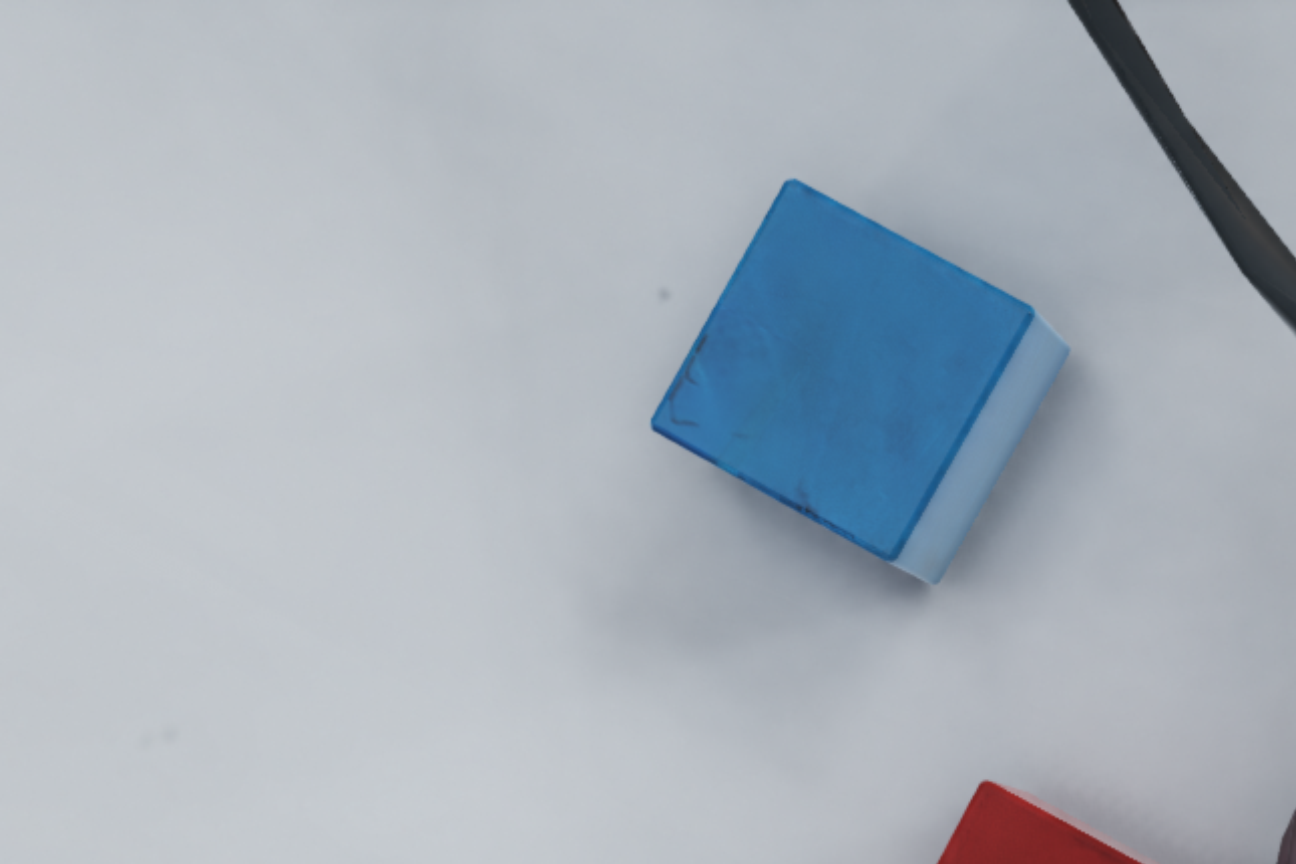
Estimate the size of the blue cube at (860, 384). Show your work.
Physical size ≈ 4.9 cm
Edge pixels: (791, 508), (934, 254)
Apparent size = √((934 - 791)² + (508 - 254)²) = 291 px
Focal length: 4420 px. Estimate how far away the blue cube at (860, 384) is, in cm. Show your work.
Distance from the camera = focal length · physical size / apparent size = 4420 · 4.9 / 291 = 74.4 cm
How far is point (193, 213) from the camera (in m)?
0.834
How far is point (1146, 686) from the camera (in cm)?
78.3
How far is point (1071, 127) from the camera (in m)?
0.795
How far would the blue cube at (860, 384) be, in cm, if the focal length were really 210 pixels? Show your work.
Distance from the camera = focal length · physical size / apparent size = 210 · 4.9 / 291 = 3.5 cm
